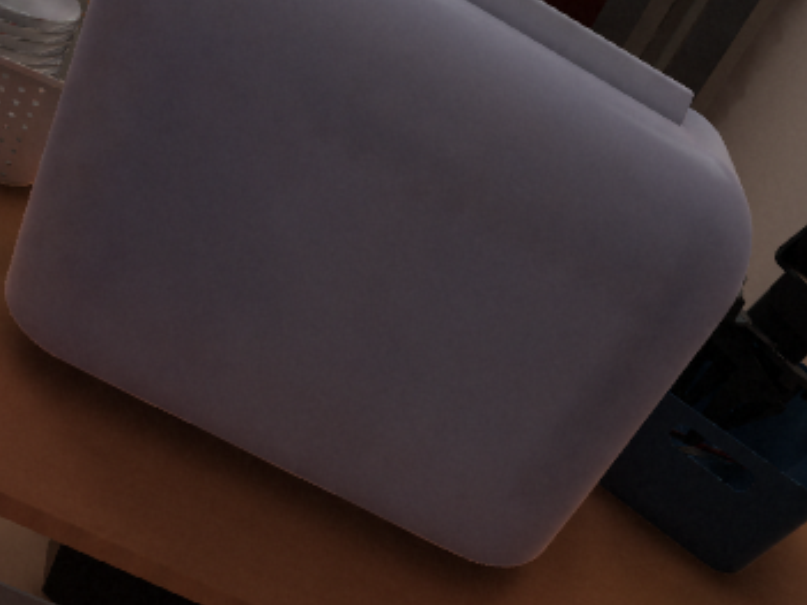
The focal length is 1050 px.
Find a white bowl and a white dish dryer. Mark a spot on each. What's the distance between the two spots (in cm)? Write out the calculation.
White bowl: at (37, 10), depth ~ 74.5 cm
White dish dryer: at (244, 56), depth ~ 48.6 cm
Offset across the image ~ 23.5 cm
Depth offset = 74.5 - 48.6 = 25.9 cm
Straight-line distance = sqrt(offset across the image**2 + depth offset**2) = sqrt(23.5**2 + 25.9**2) = 35.0 cm
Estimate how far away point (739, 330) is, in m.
0.791
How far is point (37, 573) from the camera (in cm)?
144.9
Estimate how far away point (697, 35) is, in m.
1.040
